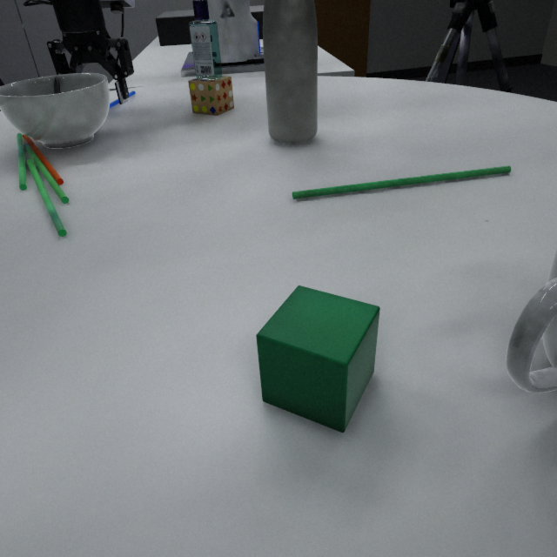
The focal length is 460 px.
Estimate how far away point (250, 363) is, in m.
0.283
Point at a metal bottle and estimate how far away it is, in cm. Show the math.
Position in the image: (289, 37)
Opposite edges: (264, 71), (317, 71)
Size in the image = 317 − 264 = 53 px
Physical size ≈ 6.9 cm
Distance = focal length × physical size / size in the image = 460 × 6.9 / 53 = 59.9 cm
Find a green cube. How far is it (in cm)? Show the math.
Position in the image: (334, 332)
Opposite edges: (291, 413), (337, 295)
Size in the image = √((337 − 291)² + (413 − 295)²) = 127 px
Physical size ≈ 6.8 cm
Distance = focal length × physical size / size in the image = 460 × 6.8 / 127 = 24.6 cm
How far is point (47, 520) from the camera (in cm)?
20.6
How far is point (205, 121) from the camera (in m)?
0.757
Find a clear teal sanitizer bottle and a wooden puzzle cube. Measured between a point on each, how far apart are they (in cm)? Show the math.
Clear teal sanitizer bottle: pixel (204, 33), depth ≈ 73.3 cm
Wooden puzzle cube: pixel (218, 100), depth ≈ 77.4 cm
Gap across the image ≈ 9.3 cm
Depth gap = 77.4 − 73.3 = 4.1 cm
Distance = √(gap across the image² + depth gap²) = √(9.3² + 4.1²) = 10.2 cm
